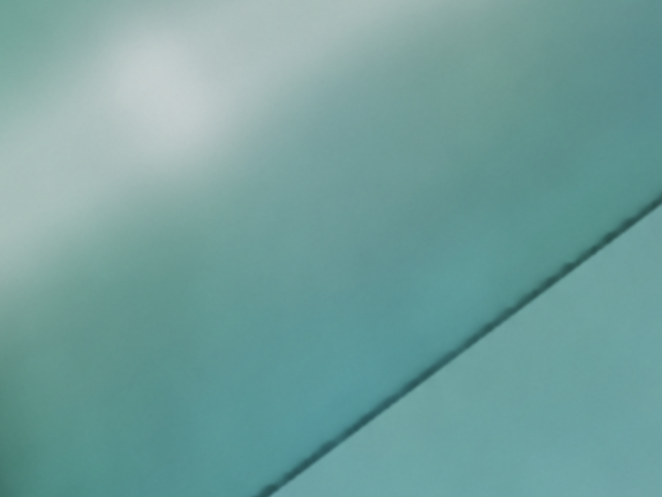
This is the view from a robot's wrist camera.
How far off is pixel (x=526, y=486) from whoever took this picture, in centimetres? 16.1 cm
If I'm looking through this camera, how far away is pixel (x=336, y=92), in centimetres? 19.7 cm
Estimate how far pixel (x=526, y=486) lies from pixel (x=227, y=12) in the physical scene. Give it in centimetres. 10.1 cm
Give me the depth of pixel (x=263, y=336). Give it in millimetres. 178 mm
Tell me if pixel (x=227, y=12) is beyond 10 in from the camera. no
